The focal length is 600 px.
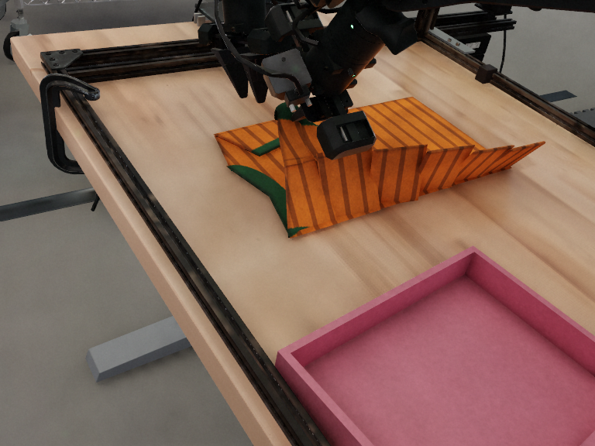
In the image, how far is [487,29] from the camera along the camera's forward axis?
4.467 ft

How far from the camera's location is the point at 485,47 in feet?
4.514

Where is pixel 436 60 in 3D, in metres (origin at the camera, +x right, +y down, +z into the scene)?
(0.276, -0.322, 1.187)

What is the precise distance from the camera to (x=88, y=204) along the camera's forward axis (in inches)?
74.76

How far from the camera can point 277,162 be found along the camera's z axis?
0.809 metres

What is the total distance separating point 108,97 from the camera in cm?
88.5

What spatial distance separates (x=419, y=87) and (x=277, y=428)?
2.445ft

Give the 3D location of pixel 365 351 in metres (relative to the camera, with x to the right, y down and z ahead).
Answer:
(0.065, 0.124, 0.578)

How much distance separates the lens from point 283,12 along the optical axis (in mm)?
674

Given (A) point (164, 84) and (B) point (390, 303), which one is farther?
(A) point (164, 84)

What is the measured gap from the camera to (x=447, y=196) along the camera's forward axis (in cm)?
81.7

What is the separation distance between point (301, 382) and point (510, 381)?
21.5 cm

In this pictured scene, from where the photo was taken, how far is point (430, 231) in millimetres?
749

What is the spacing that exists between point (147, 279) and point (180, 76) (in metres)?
0.853

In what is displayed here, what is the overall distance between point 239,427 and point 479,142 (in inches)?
33.53

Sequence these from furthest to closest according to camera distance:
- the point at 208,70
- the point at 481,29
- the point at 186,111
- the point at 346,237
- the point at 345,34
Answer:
the point at 481,29, the point at 208,70, the point at 186,111, the point at 346,237, the point at 345,34

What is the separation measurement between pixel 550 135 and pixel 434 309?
20.49 inches

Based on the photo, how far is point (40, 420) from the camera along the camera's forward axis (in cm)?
132.1

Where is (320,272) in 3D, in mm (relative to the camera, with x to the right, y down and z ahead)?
(25, 54, 662)

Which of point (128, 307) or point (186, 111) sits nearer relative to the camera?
point (186, 111)

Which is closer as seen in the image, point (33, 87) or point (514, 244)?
point (514, 244)

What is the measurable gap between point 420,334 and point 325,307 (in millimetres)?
99

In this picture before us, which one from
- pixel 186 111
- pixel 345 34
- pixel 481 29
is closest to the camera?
pixel 345 34
